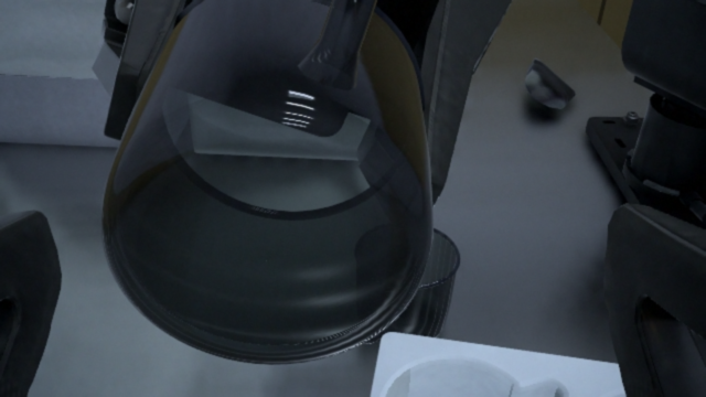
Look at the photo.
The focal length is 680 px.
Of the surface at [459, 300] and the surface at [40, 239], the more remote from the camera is the surface at [459, 300].
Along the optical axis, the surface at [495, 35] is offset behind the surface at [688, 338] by 26.1 inches.
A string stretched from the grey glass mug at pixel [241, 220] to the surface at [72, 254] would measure 14.3 inches.
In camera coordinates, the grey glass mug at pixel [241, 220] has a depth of 3.7 inches.
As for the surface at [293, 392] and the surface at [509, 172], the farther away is the surface at [509, 172].
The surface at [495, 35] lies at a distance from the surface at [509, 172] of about 11.6 inches.
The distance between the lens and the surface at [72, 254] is 16.5 inches.
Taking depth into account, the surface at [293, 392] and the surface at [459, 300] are 4.5 inches apart.
